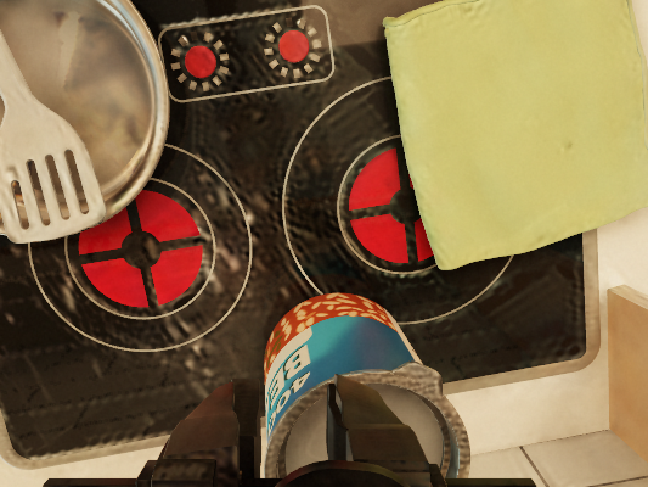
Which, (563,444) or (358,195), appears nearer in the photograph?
(358,195)

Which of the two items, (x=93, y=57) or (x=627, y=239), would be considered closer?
(x=93, y=57)

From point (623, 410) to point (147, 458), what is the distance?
22.3 cm

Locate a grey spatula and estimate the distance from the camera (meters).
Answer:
(24, 116), 0.199 meters

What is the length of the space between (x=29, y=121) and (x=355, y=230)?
131mm

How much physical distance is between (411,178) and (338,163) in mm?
31

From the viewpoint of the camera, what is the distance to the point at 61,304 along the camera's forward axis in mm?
240

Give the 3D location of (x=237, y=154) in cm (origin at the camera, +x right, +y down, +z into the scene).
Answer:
(-3.5, -3.7, 23.4)

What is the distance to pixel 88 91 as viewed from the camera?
22.1 cm

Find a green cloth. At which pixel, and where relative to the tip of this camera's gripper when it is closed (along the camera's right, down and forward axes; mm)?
(533, 146), offset (94, -90, 81)

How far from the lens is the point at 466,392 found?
0.275 metres

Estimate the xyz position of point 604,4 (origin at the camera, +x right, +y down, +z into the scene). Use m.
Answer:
(0.110, -0.094, 0.228)

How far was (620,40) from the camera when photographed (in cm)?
23.4

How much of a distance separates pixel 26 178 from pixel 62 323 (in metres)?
0.071

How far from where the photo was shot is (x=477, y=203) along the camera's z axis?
0.797 ft

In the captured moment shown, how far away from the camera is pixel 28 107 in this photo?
198 mm

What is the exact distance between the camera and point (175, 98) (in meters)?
0.227

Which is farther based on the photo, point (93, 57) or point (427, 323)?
point (427, 323)

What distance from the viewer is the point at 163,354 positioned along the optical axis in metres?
0.250
